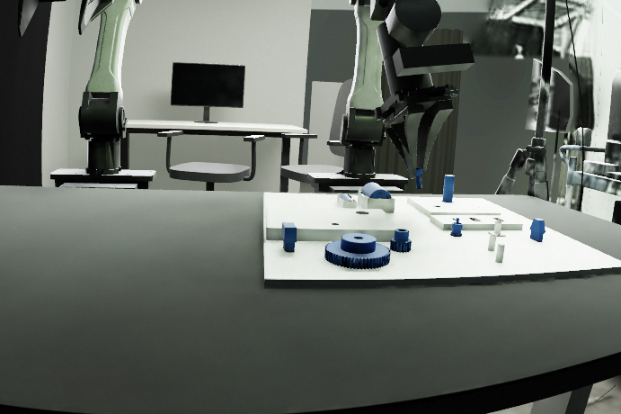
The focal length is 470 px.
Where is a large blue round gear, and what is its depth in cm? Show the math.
Pixel: (371, 253)
Edge pixels: (325, 248), (390, 254)
Apparent span = sqrt((390 - 325)^2 + (254 - 248)^2) = 65 px
True span: about 6.1 cm
Distance = focal length * true span / apparent span = 470 * 6.1 / 65 = 44.1 cm
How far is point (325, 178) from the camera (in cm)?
88.3
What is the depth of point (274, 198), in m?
0.696
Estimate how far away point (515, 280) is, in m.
0.414
